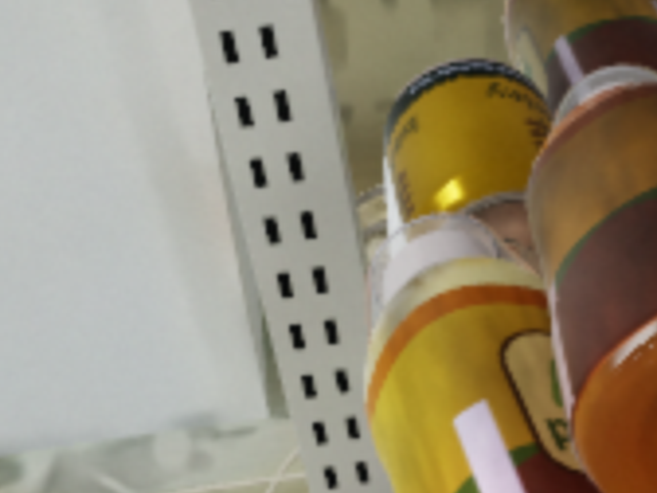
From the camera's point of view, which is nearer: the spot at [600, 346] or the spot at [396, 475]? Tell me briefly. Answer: Closer: the spot at [600, 346]
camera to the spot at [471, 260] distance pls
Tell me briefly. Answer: Its depth is about 16.9 inches.
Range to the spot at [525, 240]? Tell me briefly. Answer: Looks like 19.2 inches.
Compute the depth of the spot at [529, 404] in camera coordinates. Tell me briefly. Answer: 14.6 inches from the camera.
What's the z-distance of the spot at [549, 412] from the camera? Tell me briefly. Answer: 14.5 inches, roughly.
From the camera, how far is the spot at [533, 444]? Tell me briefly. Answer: Maybe 14.1 inches.
